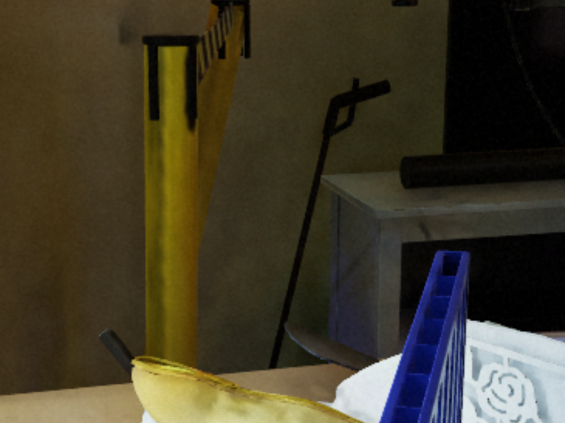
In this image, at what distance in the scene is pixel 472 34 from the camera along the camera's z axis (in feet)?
8.647

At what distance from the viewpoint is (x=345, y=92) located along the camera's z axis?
283.9 cm

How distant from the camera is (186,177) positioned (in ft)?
4.742

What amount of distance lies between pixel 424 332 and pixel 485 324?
259 millimetres

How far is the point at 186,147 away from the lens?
1437 millimetres

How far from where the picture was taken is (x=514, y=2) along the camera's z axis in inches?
68.02

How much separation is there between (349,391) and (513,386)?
0.950ft

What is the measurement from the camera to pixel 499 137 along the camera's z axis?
2701 mm

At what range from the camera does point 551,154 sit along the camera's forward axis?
2.617 metres

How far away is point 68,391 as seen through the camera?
1141 millimetres

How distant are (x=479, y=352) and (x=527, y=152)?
1846 mm

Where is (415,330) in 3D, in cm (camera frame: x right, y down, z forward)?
(5.5, 5.0, 53.5)

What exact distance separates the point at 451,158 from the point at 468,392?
1.768 metres

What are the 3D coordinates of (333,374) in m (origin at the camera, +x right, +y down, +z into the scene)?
(0.047, 0.151, 1.193)

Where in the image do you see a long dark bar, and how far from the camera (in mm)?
(534, 168), 2601 mm
